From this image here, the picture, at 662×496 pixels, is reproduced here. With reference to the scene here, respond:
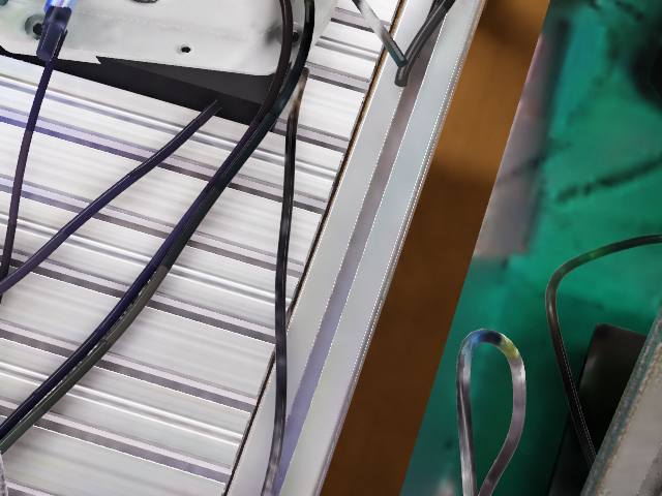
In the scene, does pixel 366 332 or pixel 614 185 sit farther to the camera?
pixel 614 185

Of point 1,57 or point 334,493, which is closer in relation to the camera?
point 1,57

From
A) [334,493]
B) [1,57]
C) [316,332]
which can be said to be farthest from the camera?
[334,493]

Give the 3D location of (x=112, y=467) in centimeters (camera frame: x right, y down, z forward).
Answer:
(-10.7, 10.7, 104.4)

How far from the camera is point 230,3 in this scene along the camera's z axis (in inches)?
43.91

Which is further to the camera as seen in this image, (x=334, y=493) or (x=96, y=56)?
(x=334, y=493)

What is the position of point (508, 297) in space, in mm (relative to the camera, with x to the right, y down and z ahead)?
(95, 26, 1147)

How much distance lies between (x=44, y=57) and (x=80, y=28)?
0.164ft

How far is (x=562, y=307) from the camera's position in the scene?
1.146m

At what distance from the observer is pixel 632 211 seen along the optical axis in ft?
3.862

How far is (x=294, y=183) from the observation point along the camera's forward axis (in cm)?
112.1

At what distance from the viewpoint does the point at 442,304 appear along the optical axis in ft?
6.353

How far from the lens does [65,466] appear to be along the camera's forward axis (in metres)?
1.043

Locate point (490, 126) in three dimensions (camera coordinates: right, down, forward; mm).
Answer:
(152, -115, 2032)

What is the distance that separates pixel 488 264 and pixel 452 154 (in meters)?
0.865

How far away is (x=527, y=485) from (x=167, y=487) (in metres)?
0.188

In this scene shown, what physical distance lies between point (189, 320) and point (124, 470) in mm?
88

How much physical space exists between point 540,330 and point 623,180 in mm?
107

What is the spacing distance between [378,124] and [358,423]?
758 millimetres

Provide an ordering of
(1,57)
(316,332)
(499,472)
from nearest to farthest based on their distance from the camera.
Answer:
(499,472), (316,332), (1,57)

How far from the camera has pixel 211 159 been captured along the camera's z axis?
113.2cm

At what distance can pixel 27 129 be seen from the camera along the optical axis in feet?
3.605

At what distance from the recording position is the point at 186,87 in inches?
44.55
